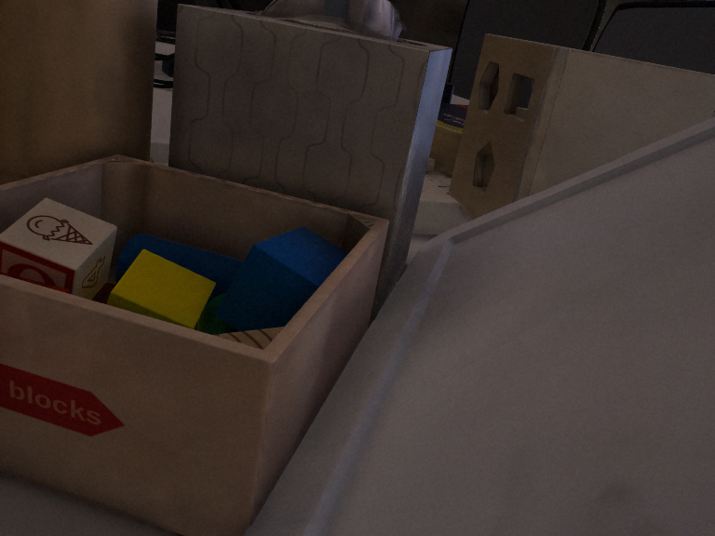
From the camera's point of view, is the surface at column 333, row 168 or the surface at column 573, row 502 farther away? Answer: the surface at column 333, row 168
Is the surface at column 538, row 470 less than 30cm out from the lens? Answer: yes
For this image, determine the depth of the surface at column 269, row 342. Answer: 15.2cm
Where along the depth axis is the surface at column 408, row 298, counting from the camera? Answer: 29.6cm
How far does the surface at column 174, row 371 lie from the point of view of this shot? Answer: 15.2cm
